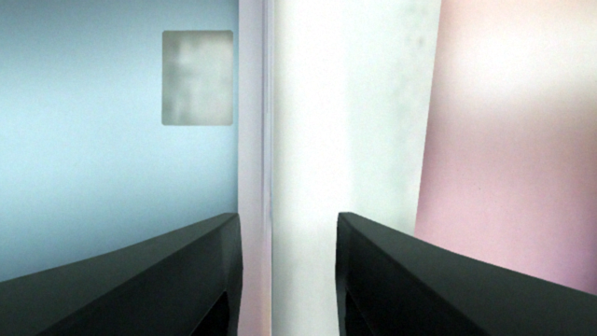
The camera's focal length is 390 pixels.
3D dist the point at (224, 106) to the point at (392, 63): 4.4 centimetres
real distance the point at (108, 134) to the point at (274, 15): 5.2 centimetres
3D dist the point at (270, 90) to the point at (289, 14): 2.3 centimetres
